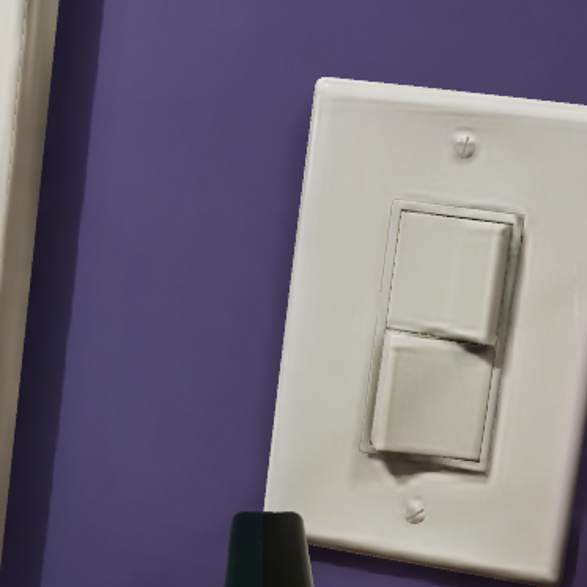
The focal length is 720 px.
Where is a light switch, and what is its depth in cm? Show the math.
Position in the image: (556, 276)
Opposite edges: (409, 563), (476, 93)
Apparent span = √((476 - 409)² + (563 - 93)²) = 475 px
Actual span ≈ 12.4 cm
Depth = focal length × actual span / apparent span = 720 × 12.4 / 475 = 18.8 cm
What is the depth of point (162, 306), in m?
0.205
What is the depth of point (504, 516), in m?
0.188
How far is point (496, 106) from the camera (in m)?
0.182
